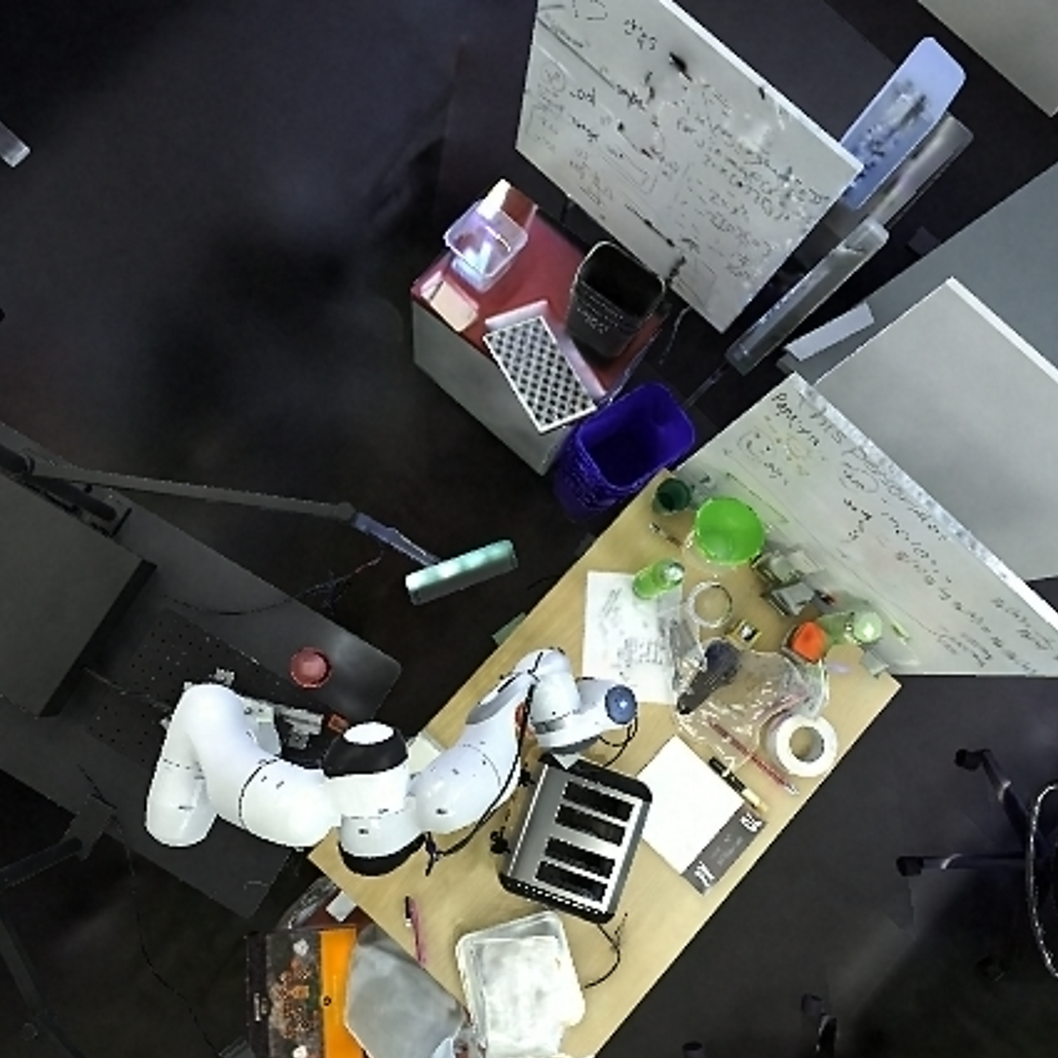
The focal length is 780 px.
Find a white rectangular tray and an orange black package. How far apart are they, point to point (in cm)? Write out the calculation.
White rectangular tray: pixel (553, 924), depth: about 162.3 cm
Orange black package: pixel (297, 1016), depth: about 174.9 cm
Difference in the image plane: about 61.9 cm
Depth difference = 174.9 - 162.3 = 12.6 cm
Total distance = sqrt(difference in the image plane^2 + depth difference^2) = sqrt(61.9^2 + 12.6^2) = 63.2 cm
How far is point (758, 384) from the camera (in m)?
2.62
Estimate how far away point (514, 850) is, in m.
1.51
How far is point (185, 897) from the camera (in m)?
2.34
